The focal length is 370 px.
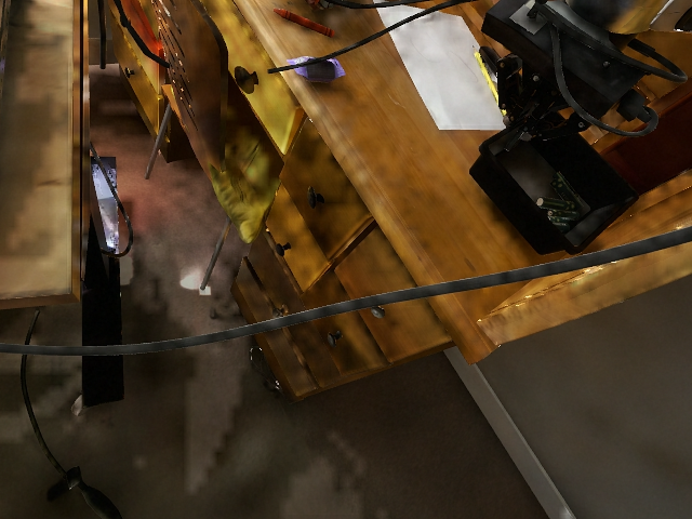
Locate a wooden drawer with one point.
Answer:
[291, 362]

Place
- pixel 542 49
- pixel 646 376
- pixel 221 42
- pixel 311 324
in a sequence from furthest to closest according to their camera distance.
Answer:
pixel 646 376 → pixel 311 324 → pixel 221 42 → pixel 542 49

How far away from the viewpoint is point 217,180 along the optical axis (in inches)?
28.07

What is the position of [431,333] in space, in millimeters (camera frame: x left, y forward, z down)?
(-104, 469, 91)

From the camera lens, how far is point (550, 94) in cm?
42.4

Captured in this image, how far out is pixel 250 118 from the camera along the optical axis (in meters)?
0.807

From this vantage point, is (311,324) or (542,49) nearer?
(542,49)

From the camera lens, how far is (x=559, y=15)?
12.93 inches

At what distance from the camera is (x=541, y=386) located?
3.617 feet

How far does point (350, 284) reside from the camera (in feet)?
1.852

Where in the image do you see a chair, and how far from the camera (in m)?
(191, 82), 0.552 m

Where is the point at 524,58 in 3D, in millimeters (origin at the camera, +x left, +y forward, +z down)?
(-158, 345, -180)

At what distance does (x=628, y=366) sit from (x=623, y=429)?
0.620 ft

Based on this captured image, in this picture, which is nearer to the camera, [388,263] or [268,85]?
[388,263]

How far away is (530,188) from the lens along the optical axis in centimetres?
52.1

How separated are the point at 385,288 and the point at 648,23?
35.8cm

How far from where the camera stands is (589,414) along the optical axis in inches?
40.15

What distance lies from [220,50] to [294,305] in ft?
1.582

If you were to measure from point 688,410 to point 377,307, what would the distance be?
0.805 metres
